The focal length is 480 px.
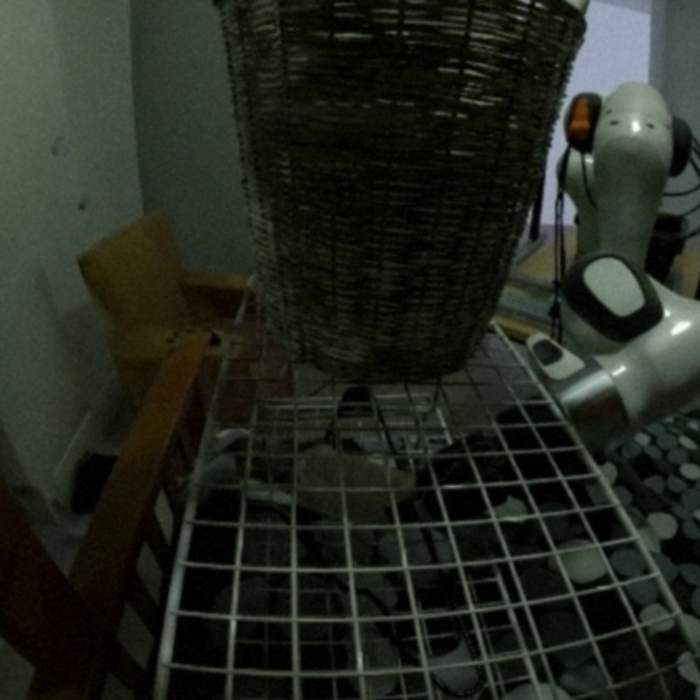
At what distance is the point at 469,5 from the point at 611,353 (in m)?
0.31

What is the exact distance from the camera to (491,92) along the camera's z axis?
0.23m

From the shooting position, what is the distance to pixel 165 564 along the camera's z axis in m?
0.60

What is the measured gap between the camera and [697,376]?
345 mm

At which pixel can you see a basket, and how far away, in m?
[293, 335], 0.356 m

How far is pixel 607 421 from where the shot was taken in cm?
36.2

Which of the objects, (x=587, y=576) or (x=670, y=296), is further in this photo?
(x=587, y=576)

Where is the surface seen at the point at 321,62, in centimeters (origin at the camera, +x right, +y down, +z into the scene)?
(-1.5, -15.2, 22.5)

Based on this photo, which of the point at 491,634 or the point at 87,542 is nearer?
the point at 87,542

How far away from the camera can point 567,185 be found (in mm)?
936

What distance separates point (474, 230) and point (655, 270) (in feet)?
4.05

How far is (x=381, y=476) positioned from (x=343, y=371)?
13.3 cm

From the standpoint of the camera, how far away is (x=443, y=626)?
51.8 cm

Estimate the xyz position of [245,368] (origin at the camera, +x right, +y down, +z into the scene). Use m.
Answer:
(-0.329, 0.059, 1.497)

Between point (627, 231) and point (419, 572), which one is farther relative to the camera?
point (419, 572)

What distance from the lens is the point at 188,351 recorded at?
800mm

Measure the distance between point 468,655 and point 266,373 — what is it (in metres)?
1.35

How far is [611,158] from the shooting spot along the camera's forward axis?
1.593ft
